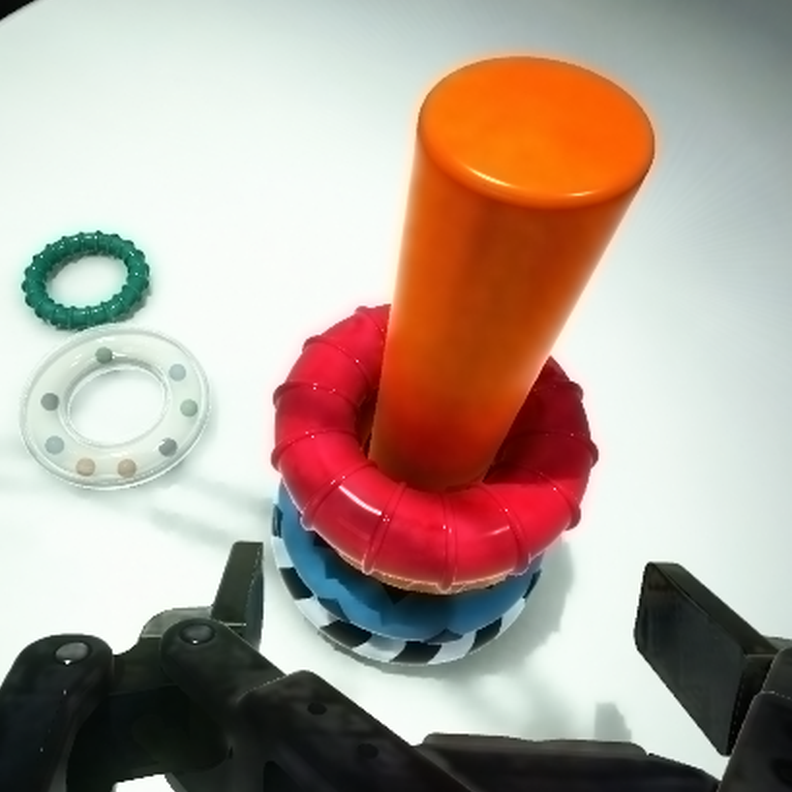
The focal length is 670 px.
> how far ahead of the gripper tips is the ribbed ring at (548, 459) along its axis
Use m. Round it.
0.02 m
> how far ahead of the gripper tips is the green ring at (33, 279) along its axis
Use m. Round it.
0.19 m
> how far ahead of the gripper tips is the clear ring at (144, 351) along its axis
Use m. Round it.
0.15 m
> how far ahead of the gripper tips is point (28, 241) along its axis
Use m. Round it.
0.22 m
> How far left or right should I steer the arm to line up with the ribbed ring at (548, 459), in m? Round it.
0.03 m right
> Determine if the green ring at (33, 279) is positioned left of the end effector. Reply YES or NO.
YES
